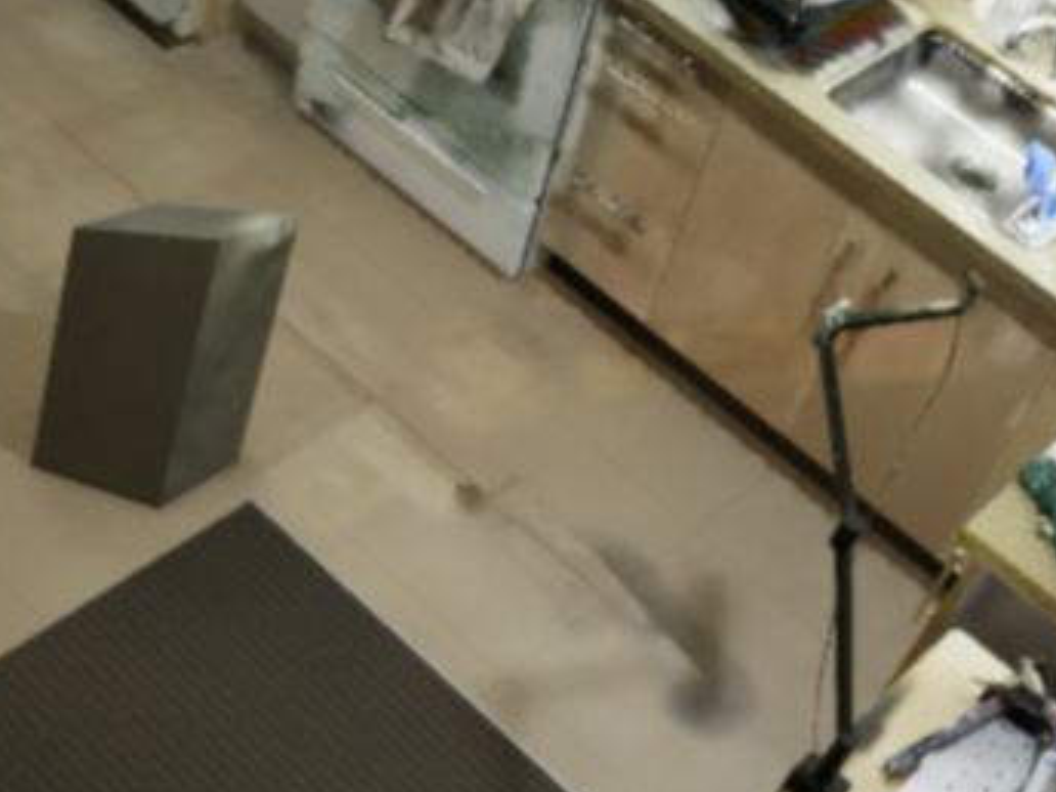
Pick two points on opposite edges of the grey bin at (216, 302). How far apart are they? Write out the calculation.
True span ~ 40.7 cm
Edge pixels: (55, 319), (260, 370)
Apparent span = sqrt((260 - 55)**2 + (370 - 319)**2) = 211 px
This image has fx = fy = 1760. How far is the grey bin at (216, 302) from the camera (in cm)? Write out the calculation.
Depth = focal length * true span / apparent span = 1760 * 40.7 / 211 = 339.5 cm
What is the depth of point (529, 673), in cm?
350.8
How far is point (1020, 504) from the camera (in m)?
2.827
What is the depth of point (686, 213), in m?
3.717
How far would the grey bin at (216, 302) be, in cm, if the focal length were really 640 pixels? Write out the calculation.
Depth = focal length * true span / apparent span = 640 * 40.7 / 211 = 123.5 cm
